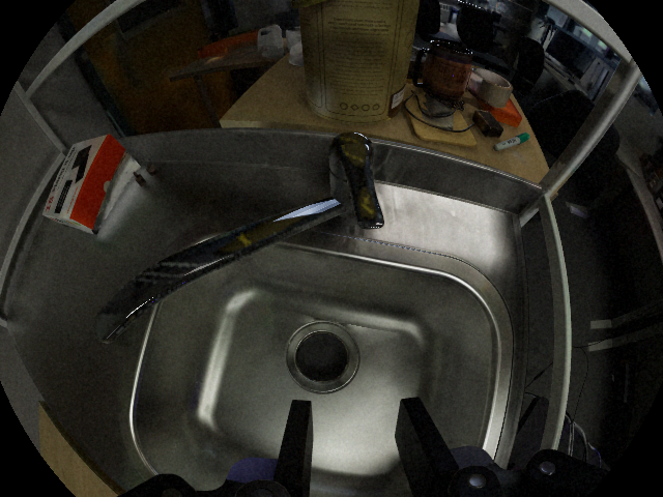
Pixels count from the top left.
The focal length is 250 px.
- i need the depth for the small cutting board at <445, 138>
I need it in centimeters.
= 34.0
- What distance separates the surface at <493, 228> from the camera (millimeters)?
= 283
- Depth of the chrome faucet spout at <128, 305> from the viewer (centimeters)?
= 11.8
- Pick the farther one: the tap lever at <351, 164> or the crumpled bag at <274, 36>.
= crumpled bag
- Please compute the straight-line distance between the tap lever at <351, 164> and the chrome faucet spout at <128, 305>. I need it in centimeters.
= 19.6
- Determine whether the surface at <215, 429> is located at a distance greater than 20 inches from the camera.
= Nope.
